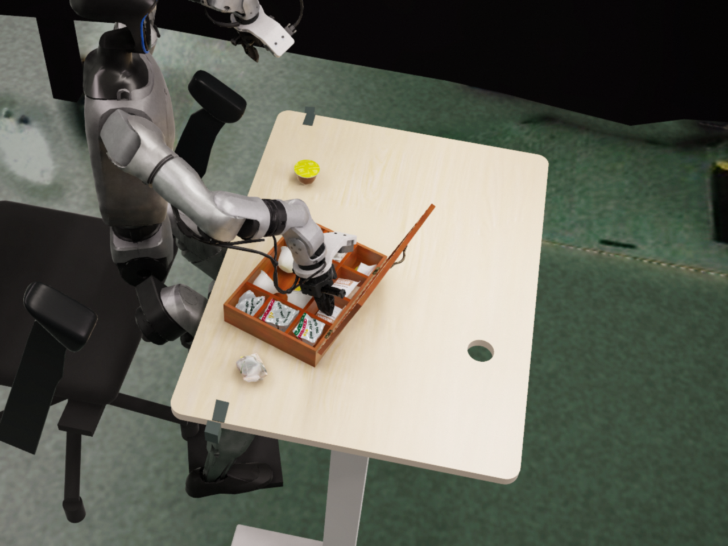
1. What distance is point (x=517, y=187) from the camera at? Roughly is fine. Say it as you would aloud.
Two hundred eight centimetres.
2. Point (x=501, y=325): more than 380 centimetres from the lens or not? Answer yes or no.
No.
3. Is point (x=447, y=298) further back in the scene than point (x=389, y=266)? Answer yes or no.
Yes.
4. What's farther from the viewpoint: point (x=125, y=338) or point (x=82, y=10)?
Point (x=125, y=338).
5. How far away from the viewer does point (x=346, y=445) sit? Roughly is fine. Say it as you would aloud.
One hundred sixty-six centimetres.
